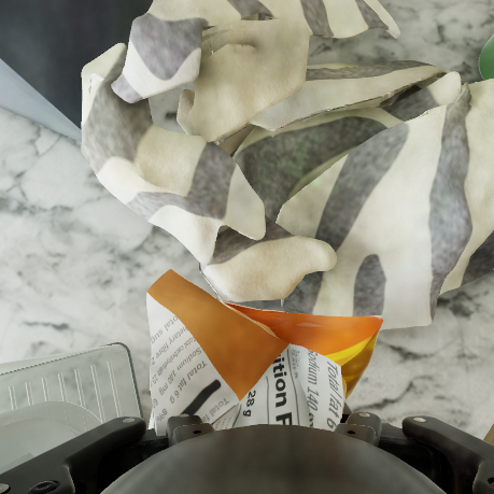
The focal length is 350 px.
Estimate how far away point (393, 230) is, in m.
0.196
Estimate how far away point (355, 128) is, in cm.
20.7
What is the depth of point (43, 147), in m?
0.244
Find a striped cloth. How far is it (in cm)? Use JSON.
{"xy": [460, 163], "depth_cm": 18.2}
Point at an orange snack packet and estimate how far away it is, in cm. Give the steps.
Location: (278, 366)
Edges: (151, 349), (350, 393)
Size in the image = sqrt((350 - 151)^2 + (393 - 349)^2) = 204 px
Actual size: about 8.2 cm
Distance = focal length * actual size / size in the image = 350 * 8.2 / 204 = 14.1 cm
